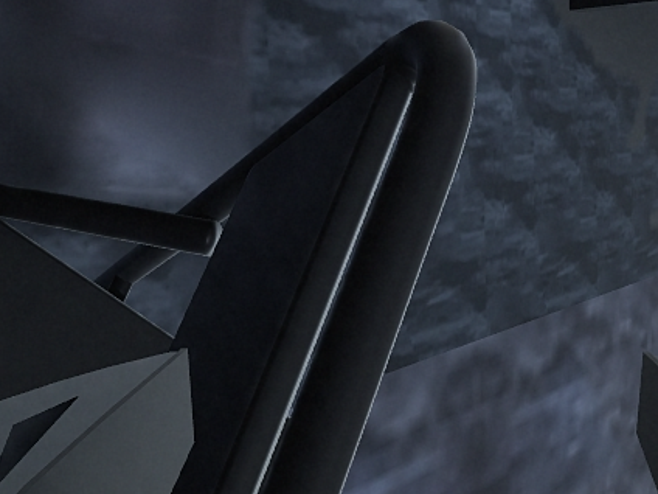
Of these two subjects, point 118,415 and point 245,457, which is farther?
point 245,457

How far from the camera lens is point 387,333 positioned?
25.6 cm

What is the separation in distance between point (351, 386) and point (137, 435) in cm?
14.6

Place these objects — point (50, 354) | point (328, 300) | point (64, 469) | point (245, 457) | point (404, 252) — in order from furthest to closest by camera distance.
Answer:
point (50, 354) > point (328, 300) > point (245, 457) > point (404, 252) > point (64, 469)

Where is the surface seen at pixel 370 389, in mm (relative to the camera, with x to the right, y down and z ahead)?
(10, 33, 252)

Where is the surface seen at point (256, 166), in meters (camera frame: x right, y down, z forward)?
(-0.029, -0.032, 0.438)

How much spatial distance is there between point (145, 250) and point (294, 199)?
255mm

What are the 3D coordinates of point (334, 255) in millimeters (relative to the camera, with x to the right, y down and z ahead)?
(2, 2, 311)

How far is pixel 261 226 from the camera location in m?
0.381

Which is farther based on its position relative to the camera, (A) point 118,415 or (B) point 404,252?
(B) point 404,252

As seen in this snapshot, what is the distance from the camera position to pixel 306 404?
249 mm

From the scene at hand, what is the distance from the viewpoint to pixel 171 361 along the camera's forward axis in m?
0.114

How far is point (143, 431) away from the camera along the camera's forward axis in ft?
0.350

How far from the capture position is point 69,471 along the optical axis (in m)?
0.090

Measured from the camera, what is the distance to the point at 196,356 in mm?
373

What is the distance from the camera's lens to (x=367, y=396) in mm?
251

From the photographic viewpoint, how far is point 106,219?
525 mm

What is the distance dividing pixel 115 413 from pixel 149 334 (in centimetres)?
54.8

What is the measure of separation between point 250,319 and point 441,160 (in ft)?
0.303

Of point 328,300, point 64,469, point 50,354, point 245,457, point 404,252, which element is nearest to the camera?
point 64,469

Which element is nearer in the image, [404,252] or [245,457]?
[404,252]

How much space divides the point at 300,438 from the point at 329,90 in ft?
0.540

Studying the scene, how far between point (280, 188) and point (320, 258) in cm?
7.9
